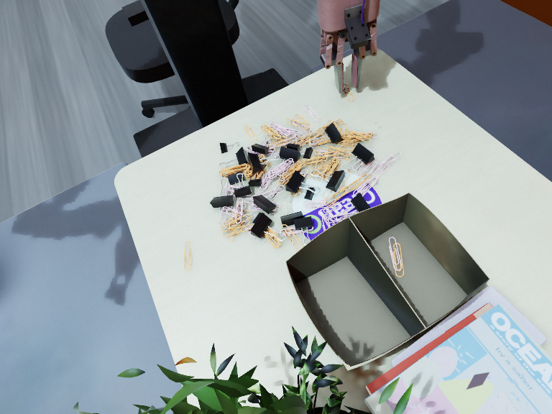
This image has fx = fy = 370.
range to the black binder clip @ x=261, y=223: 0.521 m.
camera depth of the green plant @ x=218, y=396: 0.138 m.
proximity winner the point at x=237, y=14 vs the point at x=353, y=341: The point at x=353, y=341.
